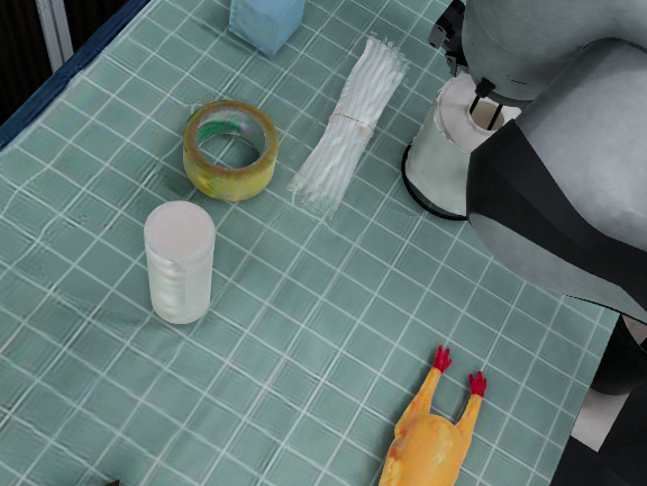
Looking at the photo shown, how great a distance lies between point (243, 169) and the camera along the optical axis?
830mm

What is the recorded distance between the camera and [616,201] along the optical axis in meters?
0.344

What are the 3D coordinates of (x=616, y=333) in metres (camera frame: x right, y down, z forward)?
(0.541, 0.167, 1.396)

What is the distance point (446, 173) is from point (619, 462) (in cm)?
60.0

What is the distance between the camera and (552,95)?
1.248ft

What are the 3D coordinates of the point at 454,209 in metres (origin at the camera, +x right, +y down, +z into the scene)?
(0.153, -0.039, 0.884)

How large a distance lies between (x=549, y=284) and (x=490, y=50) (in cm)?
15.1

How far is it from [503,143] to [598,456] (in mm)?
947

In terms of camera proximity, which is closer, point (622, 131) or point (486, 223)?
point (622, 131)

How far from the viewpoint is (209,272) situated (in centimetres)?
71.5

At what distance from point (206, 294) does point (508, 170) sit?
448 mm

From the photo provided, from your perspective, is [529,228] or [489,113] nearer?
[529,228]

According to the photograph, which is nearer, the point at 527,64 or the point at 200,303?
the point at 527,64

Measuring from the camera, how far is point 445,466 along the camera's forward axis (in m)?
0.724

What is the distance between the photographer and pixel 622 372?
145.4 centimetres

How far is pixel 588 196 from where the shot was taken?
34.6cm

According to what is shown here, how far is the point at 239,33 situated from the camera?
3.134 feet
